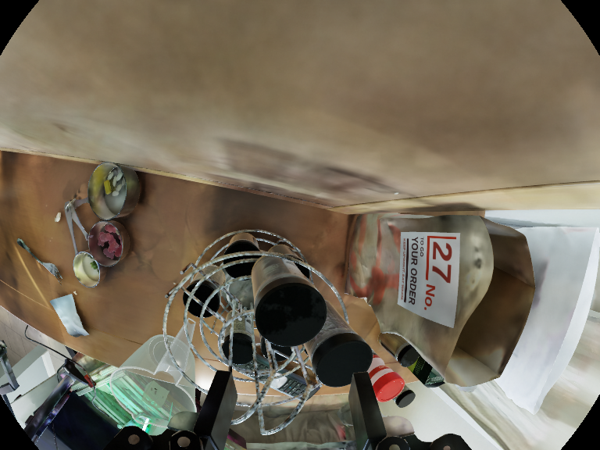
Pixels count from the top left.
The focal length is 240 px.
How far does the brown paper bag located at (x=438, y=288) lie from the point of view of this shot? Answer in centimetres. 15.5 centimetres
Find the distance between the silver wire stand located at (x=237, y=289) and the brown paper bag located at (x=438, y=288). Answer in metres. 0.286 metres
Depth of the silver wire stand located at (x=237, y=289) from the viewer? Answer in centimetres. 35.1 centimetres
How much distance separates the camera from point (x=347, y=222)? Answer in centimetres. 39.0 centimetres
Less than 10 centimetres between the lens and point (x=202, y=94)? Yes
